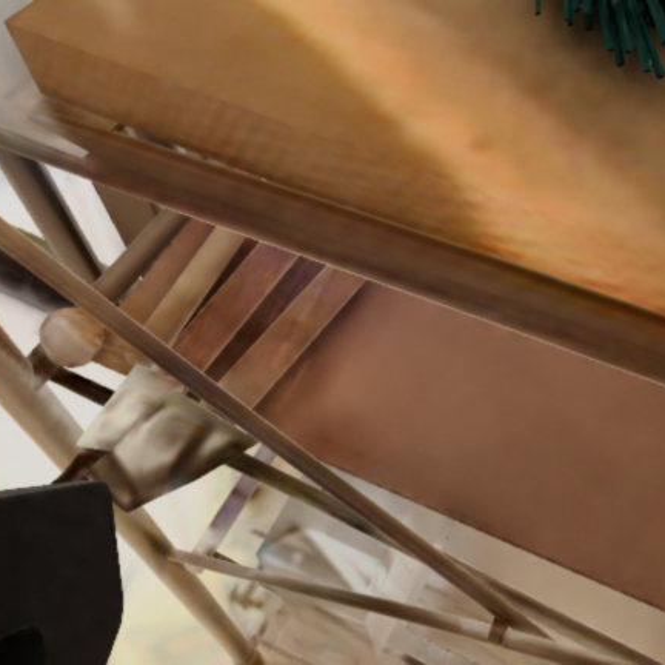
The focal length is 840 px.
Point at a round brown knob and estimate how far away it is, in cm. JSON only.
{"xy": [74, 339], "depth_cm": 45.3}
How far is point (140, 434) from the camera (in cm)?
39.6
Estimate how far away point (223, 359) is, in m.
0.457
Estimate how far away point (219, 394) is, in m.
0.333
